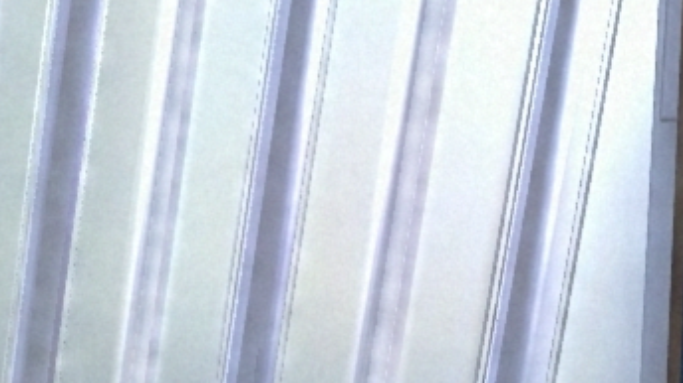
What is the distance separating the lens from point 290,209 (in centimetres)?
20.9

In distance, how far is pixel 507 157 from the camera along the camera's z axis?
17.6 cm

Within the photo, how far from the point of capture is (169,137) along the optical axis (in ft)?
0.683

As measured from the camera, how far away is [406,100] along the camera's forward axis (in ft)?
0.607

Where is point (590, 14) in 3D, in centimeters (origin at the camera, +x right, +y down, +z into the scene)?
(3.2, -2.3, 18.3)

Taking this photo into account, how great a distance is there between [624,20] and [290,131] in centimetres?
5.8

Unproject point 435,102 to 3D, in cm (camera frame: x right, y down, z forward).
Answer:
(1.2, -1.1, 18.2)

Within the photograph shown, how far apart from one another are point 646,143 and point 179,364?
77 millimetres

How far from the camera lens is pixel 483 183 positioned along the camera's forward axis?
178mm

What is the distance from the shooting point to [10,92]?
0.728 feet

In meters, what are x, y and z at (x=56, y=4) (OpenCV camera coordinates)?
(-0.043, -0.028, 0.217)

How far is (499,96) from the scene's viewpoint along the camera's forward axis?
17.7cm

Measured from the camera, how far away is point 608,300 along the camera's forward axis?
169 mm

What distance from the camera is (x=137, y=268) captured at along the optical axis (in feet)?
0.689

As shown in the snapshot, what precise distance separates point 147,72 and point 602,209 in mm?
73
